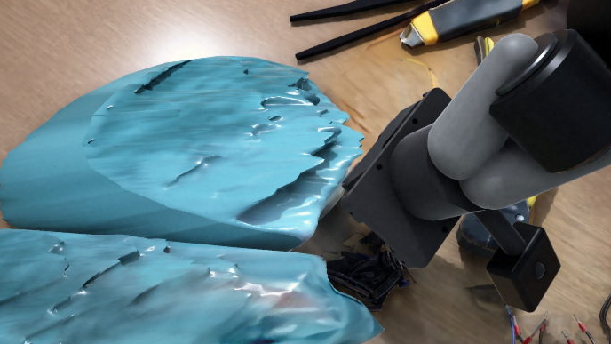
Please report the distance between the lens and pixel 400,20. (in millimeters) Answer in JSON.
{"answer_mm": 619}
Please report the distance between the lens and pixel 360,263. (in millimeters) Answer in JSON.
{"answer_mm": 512}
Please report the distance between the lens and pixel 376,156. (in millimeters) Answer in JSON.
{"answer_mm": 439}
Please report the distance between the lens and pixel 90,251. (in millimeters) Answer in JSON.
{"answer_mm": 459}
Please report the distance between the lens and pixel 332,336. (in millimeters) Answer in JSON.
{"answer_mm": 403}
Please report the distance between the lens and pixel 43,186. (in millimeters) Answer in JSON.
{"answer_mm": 521}
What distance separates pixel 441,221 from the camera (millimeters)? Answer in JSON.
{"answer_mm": 428}
